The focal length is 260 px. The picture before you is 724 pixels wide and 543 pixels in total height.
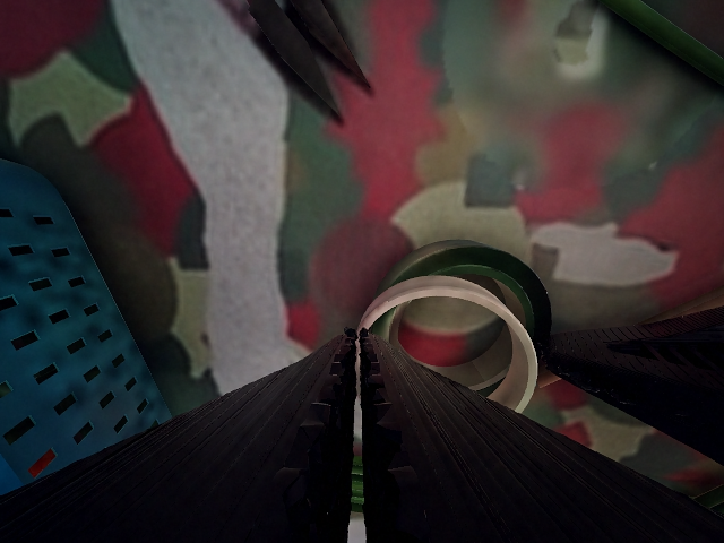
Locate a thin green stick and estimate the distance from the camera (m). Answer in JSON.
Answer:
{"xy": [692, 48], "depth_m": 0.074}

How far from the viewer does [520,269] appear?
0.274 feet

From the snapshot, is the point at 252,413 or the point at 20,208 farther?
the point at 20,208

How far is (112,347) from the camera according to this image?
0.090 meters

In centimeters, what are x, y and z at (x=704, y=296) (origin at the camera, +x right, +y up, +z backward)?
(12.7, -0.9, -9.6)

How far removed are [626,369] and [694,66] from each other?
9.3 cm

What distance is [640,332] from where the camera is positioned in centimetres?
8.0

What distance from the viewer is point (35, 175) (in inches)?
3.21

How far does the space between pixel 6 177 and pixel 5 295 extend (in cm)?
3.5

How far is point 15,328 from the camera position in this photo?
0.209 feet

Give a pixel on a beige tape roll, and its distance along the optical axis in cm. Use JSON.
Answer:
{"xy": [526, 371], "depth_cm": 6.7}

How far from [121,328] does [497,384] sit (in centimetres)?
14.2

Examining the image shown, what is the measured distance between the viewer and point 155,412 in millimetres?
102

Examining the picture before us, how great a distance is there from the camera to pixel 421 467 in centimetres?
1.8

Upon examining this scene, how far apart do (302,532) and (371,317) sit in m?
0.054

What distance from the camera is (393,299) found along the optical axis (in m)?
0.067

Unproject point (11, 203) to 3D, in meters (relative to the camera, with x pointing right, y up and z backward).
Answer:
(-0.096, 0.019, -0.071)

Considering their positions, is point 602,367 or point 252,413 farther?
point 602,367

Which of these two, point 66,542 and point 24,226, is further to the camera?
point 24,226
